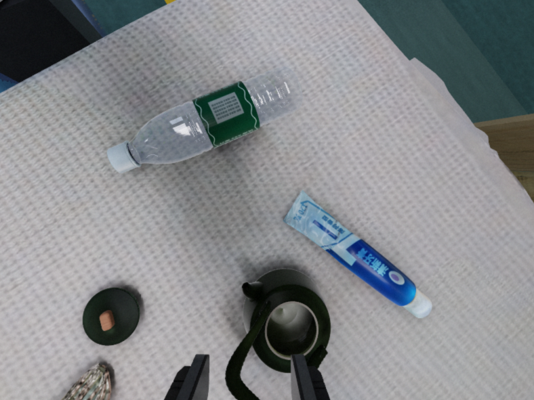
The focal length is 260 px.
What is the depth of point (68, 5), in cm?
45.7
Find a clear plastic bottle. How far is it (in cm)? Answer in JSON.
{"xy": [173, 125], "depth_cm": 27.3}
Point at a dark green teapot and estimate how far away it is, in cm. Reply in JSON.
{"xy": [299, 316], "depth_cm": 31.6}
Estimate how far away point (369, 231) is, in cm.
34.2
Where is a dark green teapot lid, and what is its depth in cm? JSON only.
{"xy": [104, 323], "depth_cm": 27.3}
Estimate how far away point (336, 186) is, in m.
0.346
